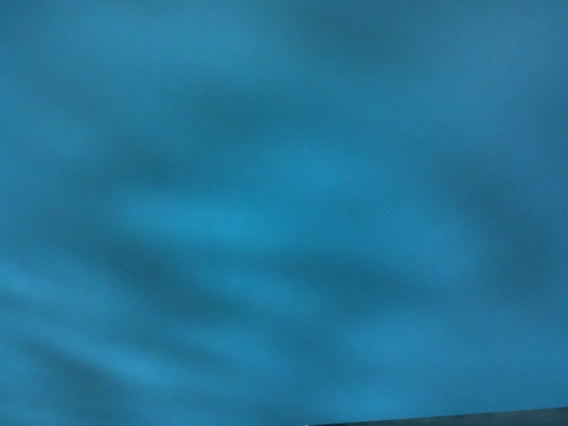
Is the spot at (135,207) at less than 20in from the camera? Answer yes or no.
No.
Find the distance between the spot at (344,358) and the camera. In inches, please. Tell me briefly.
In this image, the depth of the spot at (344,358) is roughly 56.0in.
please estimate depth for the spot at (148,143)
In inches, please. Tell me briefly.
The distance from the camera to the spot at (148,143) is 40.0in.
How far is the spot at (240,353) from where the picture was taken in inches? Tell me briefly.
From the lens, the spot at (240,353) is about 57.7in away.
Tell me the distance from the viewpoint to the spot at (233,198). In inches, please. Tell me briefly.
The spot at (233,198) has a depth from the camera of 42.7in.
